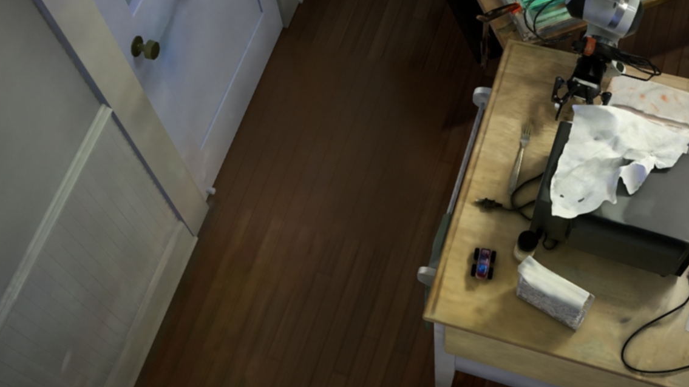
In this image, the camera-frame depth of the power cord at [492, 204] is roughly 2.14 meters.
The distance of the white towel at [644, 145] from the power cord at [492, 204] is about 0.39 meters.
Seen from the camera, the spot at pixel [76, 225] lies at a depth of 2.38 meters.
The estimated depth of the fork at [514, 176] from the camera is 2.18 meters.
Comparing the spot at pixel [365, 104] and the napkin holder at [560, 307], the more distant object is the spot at pixel [365, 104].
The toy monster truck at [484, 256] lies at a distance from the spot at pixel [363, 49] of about 1.59 meters.
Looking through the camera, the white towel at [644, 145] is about 1.93 meters away.
